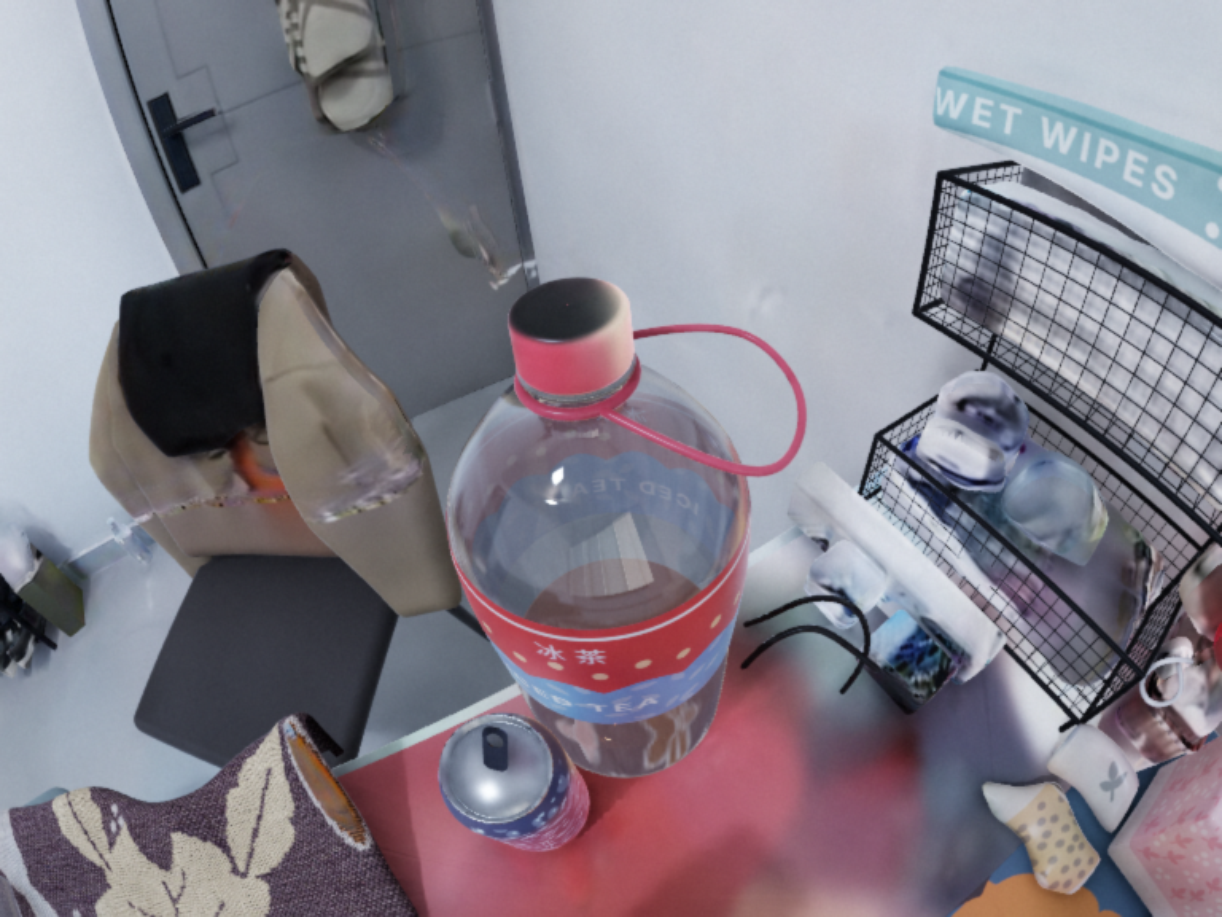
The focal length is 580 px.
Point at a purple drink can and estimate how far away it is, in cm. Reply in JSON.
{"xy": [517, 793], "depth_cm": 22.6}
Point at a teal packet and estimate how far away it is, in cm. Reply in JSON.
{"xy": [1023, 123], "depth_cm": 22.8}
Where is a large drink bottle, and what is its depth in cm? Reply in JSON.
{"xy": [552, 577], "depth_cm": 15.6}
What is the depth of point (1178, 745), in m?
0.204
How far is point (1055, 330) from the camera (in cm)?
23.0
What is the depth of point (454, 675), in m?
1.132
